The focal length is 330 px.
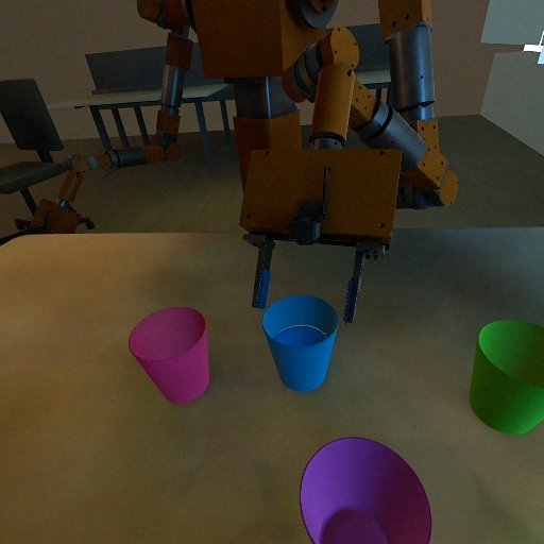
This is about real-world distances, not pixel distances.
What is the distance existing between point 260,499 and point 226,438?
0.06 meters

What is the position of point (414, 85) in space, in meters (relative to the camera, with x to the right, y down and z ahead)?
(0.232, -0.303, 0.540)

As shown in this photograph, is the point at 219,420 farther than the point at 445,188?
No

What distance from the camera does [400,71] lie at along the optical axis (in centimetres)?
54.6

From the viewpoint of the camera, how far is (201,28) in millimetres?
812

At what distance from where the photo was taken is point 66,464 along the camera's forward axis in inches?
12.43

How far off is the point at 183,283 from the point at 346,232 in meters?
0.32

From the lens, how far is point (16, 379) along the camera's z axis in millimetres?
407

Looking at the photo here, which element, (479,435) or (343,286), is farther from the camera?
(343,286)

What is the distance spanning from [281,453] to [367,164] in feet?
0.94

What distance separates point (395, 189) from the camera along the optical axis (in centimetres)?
31.6

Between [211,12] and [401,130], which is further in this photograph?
[211,12]

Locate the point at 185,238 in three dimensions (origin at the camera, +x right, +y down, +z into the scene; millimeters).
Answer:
(-176, -68, 678)

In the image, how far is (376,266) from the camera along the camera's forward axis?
21.30 inches

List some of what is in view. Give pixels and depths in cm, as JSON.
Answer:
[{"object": "blue cup", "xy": [298, 340], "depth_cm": 36.3}, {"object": "pink cup", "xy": [176, 340], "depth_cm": 38.5}]

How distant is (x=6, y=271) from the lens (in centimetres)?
62.8

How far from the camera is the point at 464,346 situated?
1.283 feet

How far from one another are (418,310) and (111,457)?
1.292 feet
